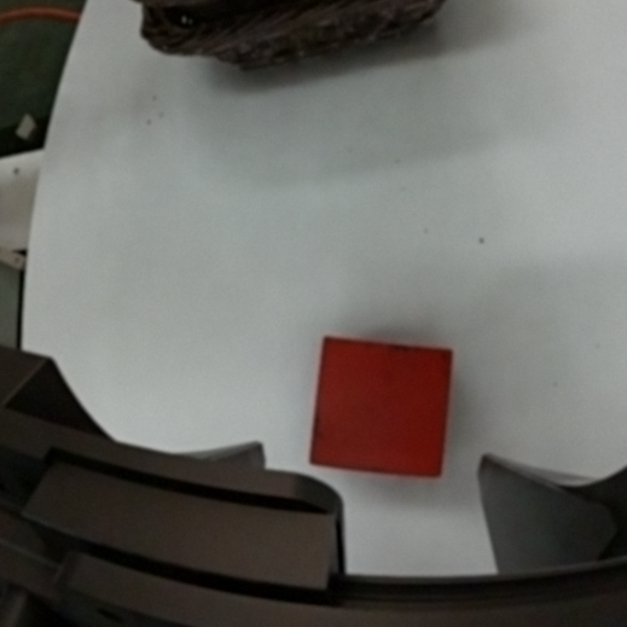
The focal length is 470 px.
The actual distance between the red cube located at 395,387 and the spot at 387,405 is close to 0.8 centimetres.
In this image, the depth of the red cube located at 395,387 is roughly 17.4 centimetres.
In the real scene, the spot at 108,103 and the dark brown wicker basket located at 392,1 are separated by 19.3 centimetres, point to point.
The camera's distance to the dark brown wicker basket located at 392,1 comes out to 18.3 centimetres.
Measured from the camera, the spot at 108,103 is 27.0 centimetres away.
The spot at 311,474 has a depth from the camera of 22.3 centimetres.
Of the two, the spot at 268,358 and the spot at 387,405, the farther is the spot at 268,358.
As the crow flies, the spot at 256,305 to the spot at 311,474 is 8.7 centimetres.
